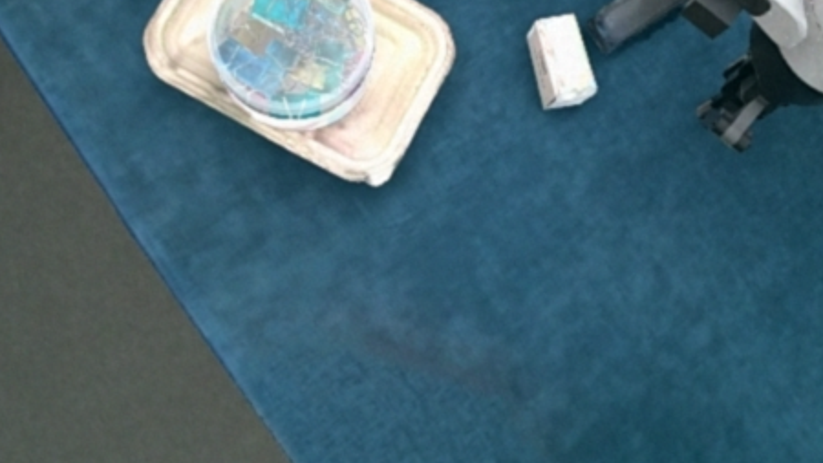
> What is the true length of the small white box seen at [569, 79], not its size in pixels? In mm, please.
about 63 millimeters
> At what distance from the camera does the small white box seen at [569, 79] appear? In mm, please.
about 773 millimeters
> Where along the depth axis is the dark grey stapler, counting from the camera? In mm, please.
about 791 millimeters
